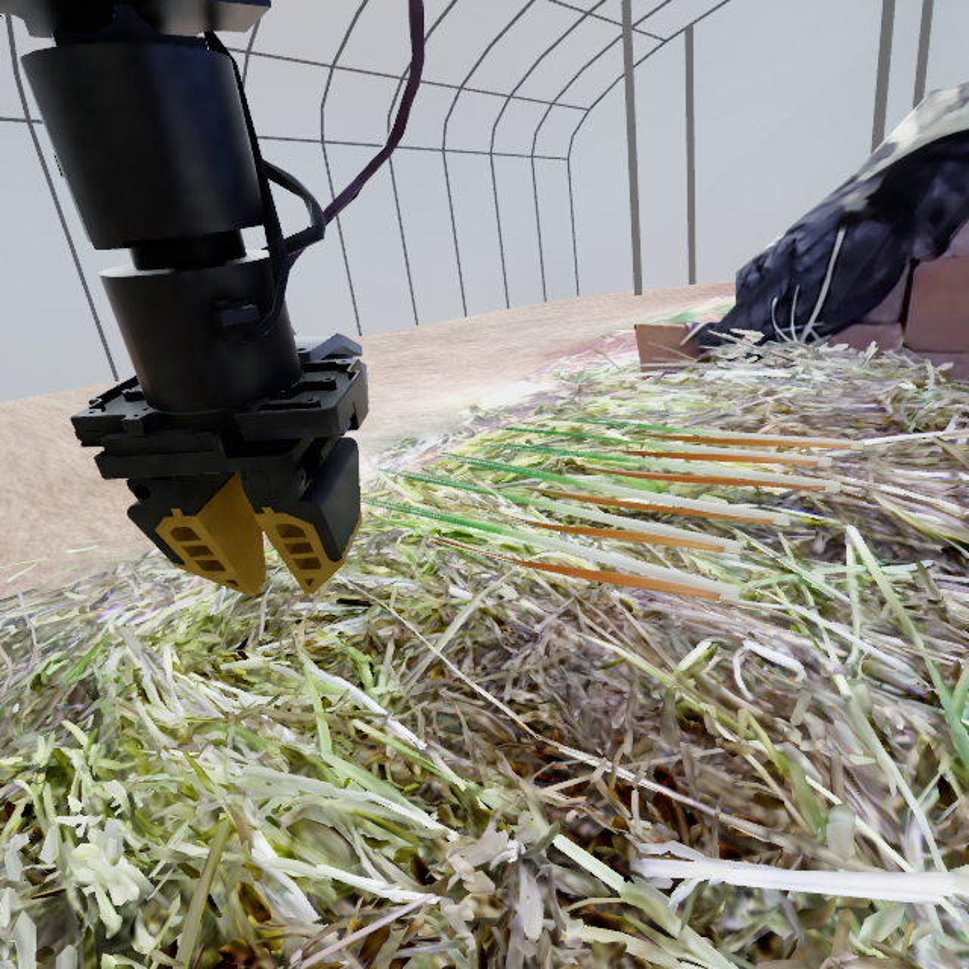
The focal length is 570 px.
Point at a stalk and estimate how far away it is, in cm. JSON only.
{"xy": [763, 477], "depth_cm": 53.7}
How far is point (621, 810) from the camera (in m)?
0.295
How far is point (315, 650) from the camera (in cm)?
50.8
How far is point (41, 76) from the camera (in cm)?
15.5
